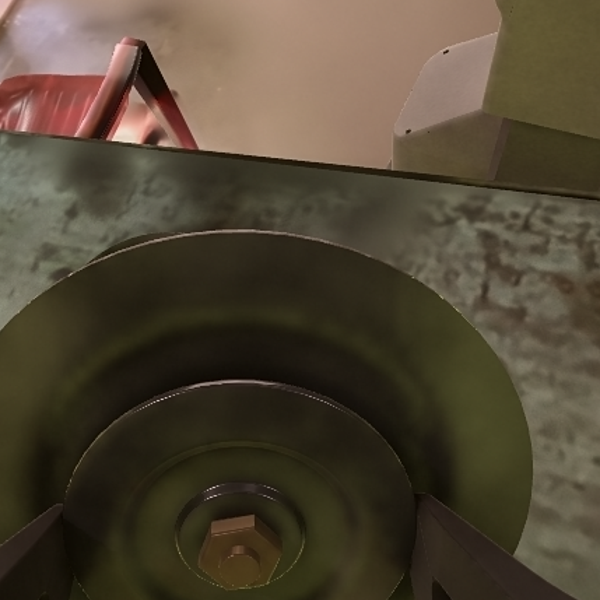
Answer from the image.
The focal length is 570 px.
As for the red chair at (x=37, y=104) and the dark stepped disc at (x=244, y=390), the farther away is the red chair.
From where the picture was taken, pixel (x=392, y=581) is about 111 mm away.
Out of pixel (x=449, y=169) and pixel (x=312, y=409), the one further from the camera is pixel (x=449, y=169).
